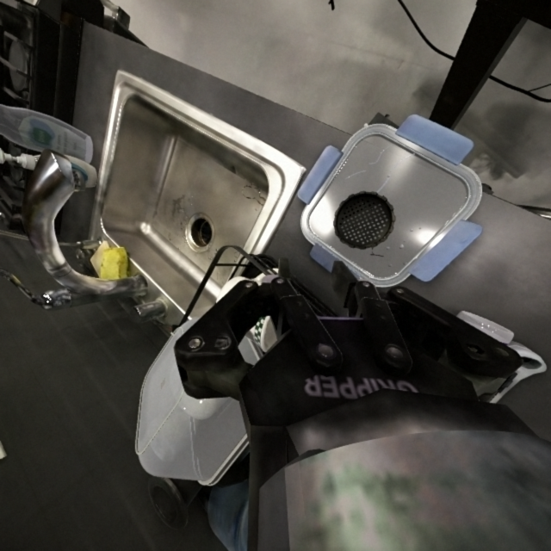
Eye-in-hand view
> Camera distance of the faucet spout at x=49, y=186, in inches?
11 inches
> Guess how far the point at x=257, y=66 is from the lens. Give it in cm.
120 centimetres
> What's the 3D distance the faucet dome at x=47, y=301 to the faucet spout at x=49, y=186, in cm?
23 centimetres
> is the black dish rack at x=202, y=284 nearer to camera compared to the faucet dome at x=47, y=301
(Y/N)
Y
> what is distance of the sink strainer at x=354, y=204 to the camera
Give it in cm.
28 centimetres
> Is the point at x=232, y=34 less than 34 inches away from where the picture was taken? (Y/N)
N
